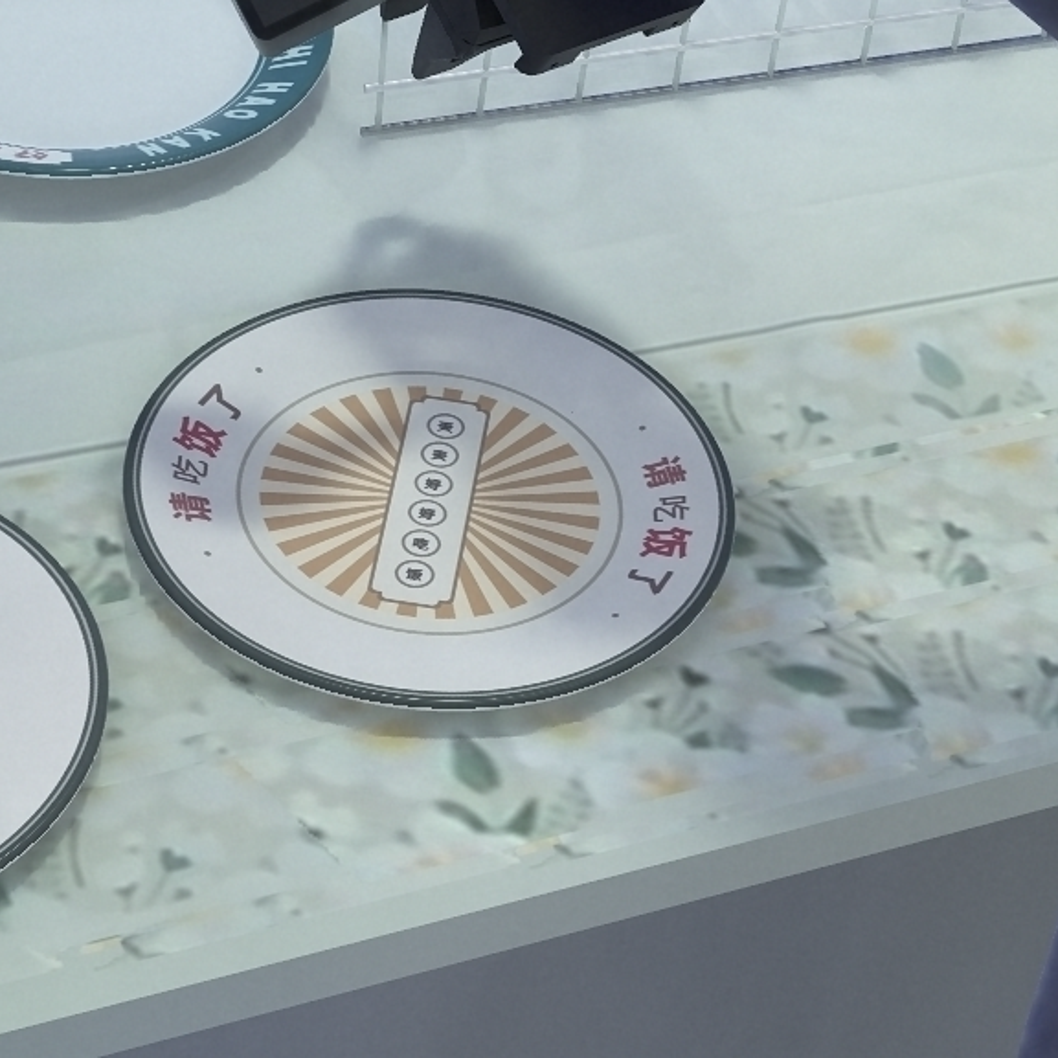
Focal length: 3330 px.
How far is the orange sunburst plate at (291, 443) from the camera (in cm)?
98.1
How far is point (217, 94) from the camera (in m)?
1.119
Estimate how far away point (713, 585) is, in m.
0.962
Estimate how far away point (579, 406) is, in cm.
102.1
